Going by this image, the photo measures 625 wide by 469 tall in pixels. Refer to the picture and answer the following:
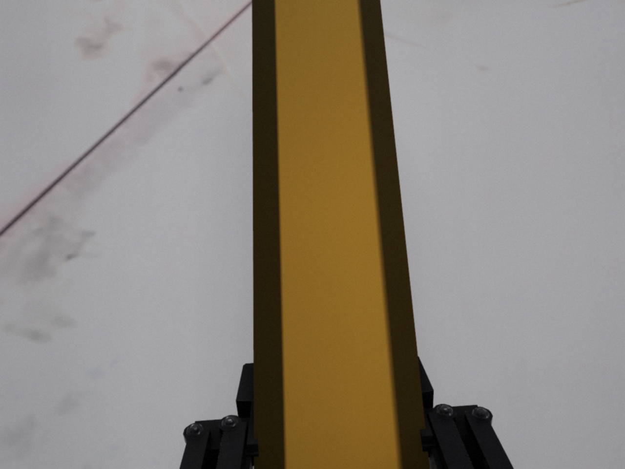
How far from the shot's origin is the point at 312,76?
18.4 cm

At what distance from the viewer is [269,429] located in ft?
0.476

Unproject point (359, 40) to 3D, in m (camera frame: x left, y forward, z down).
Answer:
(-0.018, 0.189, -0.072)

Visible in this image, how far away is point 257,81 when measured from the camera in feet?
0.599

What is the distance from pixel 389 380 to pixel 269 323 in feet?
0.130

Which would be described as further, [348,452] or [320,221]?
[320,221]

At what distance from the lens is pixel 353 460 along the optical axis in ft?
0.468

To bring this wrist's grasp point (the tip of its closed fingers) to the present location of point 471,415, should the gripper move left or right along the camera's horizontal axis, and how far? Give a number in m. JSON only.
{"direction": "right", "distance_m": 0.040}

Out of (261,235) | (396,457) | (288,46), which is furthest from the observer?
(288,46)

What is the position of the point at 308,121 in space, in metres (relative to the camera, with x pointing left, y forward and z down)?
(0.001, 0.177, -0.039)

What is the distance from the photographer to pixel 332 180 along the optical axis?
17.0 centimetres

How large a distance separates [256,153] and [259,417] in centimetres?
8.5

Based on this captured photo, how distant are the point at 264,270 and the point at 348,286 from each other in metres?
0.027

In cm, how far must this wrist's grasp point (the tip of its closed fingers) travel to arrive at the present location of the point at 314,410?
3.2

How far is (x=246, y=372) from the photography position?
0.565 ft

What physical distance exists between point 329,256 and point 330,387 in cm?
4.0

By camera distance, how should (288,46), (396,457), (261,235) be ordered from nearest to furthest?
(396,457), (261,235), (288,46)

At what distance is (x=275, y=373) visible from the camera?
0.492ft

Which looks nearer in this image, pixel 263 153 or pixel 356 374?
pixel 356 374

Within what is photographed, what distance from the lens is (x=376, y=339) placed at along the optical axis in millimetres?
153

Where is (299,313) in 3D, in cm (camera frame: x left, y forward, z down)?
(0.4, 15.6, 2.4)

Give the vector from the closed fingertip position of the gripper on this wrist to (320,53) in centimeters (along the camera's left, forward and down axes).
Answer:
(0.4, 0.9, -11.8)

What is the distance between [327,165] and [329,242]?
27 mm

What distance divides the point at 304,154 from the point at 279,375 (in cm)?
7.3

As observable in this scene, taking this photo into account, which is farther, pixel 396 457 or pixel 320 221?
pixel 320 221

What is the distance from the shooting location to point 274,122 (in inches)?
6.98
